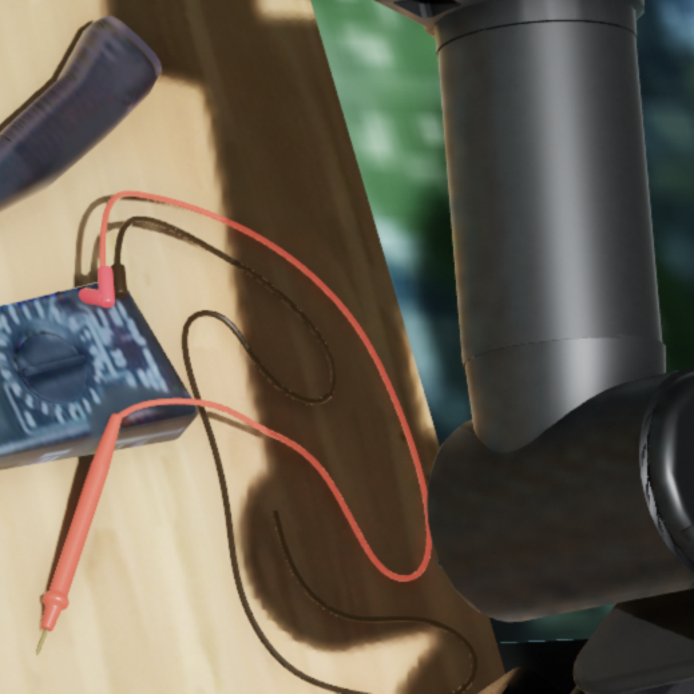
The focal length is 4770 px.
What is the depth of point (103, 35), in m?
2.079
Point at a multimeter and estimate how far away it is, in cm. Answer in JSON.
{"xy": [48, 391], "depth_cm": 196.8}
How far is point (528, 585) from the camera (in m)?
1.751
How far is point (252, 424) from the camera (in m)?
2.028
